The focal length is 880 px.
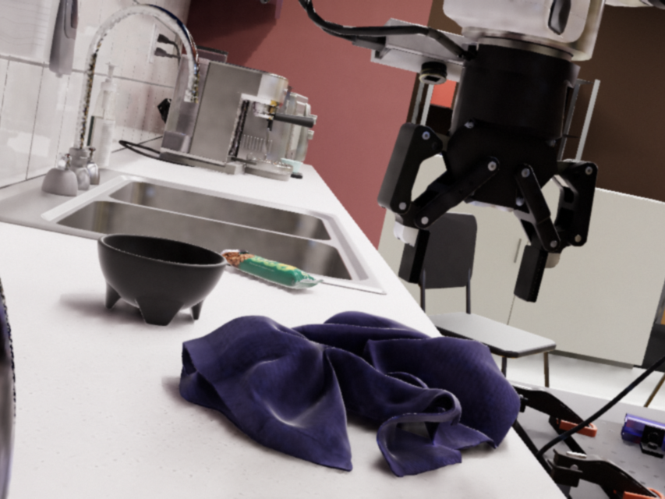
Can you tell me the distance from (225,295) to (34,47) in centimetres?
41.9

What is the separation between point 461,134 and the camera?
57.5cm

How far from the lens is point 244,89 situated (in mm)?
2447

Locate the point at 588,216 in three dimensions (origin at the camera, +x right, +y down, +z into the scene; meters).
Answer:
(0.178, -0.023, 0.610)

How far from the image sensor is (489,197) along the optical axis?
1.932ft

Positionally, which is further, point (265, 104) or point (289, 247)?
point (265, 104)

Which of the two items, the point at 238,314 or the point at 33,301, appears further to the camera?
the point at 238,314

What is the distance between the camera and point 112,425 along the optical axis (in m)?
0.548

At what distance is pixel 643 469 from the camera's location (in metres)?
0.881

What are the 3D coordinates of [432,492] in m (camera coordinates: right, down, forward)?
(0.063, 0.153, 0.550)

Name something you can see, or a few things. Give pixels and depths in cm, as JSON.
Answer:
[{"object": "black bowl", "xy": [171, 276], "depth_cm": 77.3}, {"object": "clear soap pump bottle", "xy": [105, 99], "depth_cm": 187.2}, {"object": "purple cloth", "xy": [446, 391], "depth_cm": 60.0}, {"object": "faucet spout", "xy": [105, 28], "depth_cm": 146.4}, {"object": "portafilter handle", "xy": [300, 120], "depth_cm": 252.7}, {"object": "silver espresso machine", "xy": [224, 90], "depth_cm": 244.9}]

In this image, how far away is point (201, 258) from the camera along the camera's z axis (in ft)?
2.860

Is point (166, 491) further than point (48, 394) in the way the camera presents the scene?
No

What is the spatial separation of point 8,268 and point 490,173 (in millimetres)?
535

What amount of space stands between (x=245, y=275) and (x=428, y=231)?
55.4 cm

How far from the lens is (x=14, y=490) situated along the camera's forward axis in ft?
1.446

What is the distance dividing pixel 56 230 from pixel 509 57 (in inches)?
29.16

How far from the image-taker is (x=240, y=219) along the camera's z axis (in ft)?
6.337
